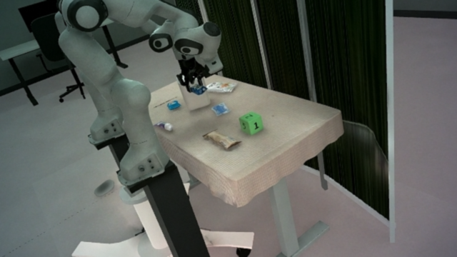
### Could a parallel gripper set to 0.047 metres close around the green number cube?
no

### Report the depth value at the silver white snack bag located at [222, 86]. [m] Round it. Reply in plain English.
2.1 metres, roughly.

